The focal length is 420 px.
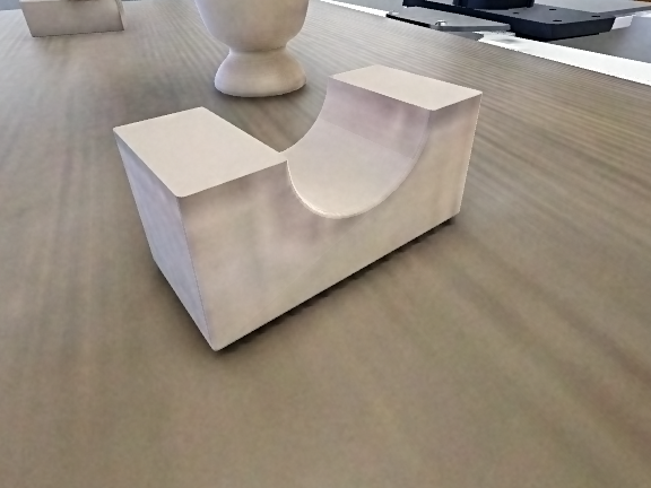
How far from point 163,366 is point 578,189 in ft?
0.34

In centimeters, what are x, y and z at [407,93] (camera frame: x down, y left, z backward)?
(-3.0, -1.6, -8.0)

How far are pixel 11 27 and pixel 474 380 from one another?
41.8cm

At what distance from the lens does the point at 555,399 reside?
0.207ft

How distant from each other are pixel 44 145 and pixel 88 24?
0.698 feet

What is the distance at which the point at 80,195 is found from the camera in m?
0.11

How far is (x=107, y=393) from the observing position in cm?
6.5

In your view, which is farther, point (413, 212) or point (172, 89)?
point (172, 89)

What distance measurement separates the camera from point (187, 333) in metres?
0.07

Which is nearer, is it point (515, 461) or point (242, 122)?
point (515, 461)

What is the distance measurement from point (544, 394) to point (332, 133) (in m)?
0.06

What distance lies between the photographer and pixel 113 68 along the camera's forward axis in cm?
21.2

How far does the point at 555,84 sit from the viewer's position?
0.18 metres

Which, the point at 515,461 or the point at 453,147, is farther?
the point at 453,147

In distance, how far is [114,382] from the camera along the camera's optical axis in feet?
0.22

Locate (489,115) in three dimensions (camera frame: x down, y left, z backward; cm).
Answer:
(-4.8, -6.0, -14.9)

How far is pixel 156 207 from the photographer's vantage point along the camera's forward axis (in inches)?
2.47
